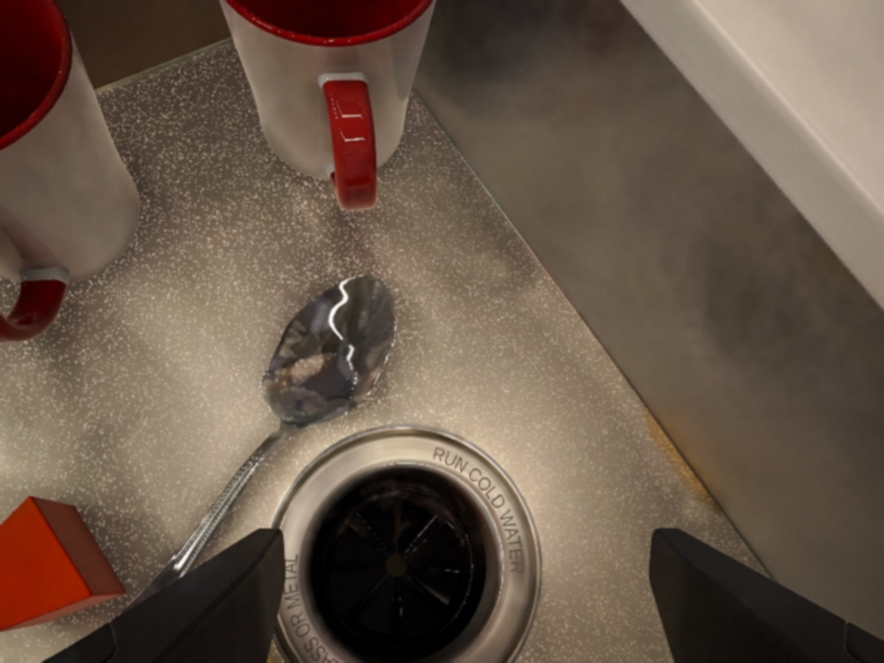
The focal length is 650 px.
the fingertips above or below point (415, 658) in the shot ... above
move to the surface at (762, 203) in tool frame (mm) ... 94 right; 56 up; 104 forward
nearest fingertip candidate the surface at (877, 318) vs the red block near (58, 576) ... surface at (877, 318)
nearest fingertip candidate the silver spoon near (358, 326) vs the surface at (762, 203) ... surface at (762, 203)
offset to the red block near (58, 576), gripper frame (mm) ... 141 left; 75 down; 104 forward
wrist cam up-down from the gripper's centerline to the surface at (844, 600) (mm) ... 103 down
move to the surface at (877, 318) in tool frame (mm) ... 120 right; 24 up; 82 forward
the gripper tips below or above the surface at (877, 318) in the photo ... below
